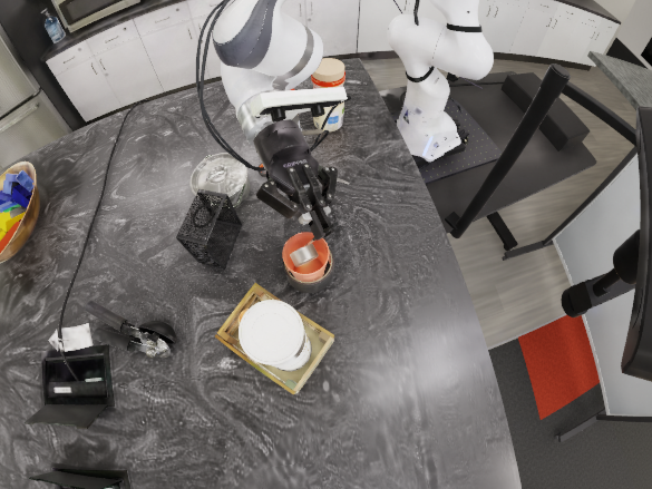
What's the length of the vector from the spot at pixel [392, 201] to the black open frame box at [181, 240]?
Roughly 417 mm
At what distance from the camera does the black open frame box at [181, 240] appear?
Roughly 498 mm
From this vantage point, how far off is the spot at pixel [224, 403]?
Roughly 483 mm
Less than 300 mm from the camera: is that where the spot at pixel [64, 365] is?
No
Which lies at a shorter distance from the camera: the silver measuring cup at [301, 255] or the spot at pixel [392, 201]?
The silver measuring cup at [301, 255]
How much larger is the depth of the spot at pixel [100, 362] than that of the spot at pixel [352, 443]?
Roughly 78 mm
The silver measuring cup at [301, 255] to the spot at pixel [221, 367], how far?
Roughly 244 mm
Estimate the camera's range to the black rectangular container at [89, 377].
Roughly 517 mm
